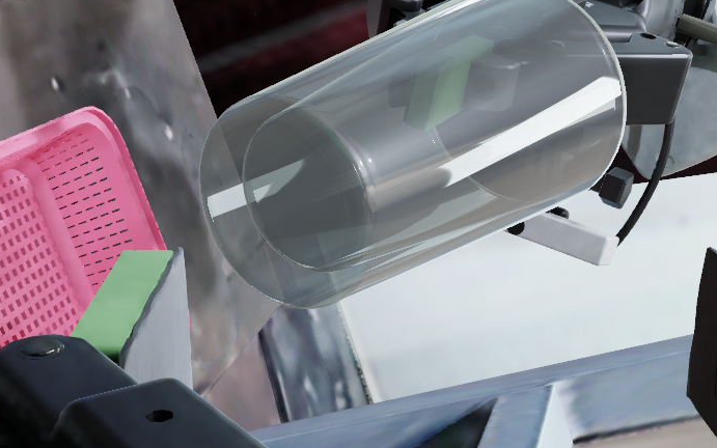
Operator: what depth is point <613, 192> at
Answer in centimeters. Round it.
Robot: roughly 49 centimeters
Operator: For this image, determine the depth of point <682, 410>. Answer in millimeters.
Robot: roughly 894 millimeters
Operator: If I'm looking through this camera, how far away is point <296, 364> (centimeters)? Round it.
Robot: roughly 211 centimeters
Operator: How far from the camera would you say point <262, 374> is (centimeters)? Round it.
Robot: roughly 199 centimeters
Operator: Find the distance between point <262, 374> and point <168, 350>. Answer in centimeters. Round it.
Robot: roughly 186 centimeters
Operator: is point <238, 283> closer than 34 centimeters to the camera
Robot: no
